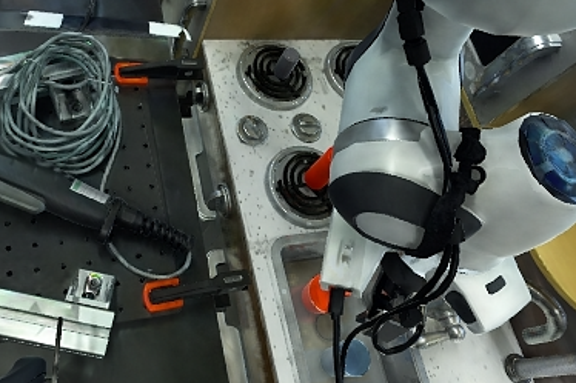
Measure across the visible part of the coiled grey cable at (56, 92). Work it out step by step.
Actual size: about 11.5 cm
Edge pixels: (18, 72), (116, 124)
Size in the image = sqrt((116 - 18)^2 + (124 - 72)^2) = 111 px
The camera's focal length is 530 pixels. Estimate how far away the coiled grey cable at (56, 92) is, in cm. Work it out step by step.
Depth = focal length * actual size / size in the image = 530 * 11.5 / 111 = 54.9 cm
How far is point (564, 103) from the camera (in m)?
0.610
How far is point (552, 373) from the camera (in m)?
0.700
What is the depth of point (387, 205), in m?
0.377
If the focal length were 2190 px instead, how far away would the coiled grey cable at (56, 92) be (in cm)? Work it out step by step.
Depth = focal length * actual size / size in the image = 2190 * 11.5 / 111 = 226.9 cm
